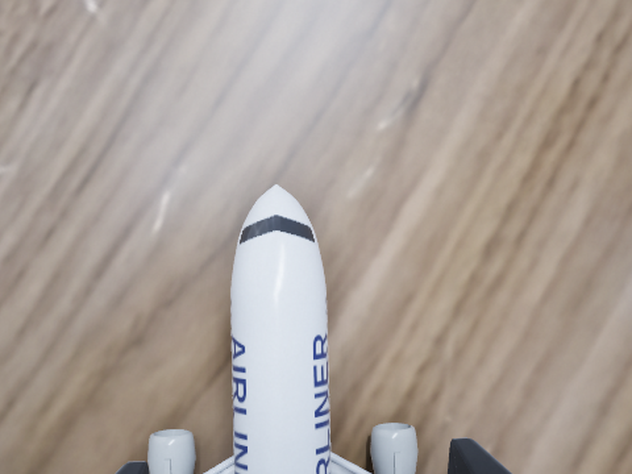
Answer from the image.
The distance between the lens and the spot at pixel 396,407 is 16.8 cm.
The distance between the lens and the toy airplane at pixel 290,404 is 14.4 cm.
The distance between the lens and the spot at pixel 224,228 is 16.9 cm.
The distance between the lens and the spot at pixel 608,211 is 17.1 cm.
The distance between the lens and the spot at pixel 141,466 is 10.8 cm.
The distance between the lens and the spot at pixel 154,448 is 15.7 cm.
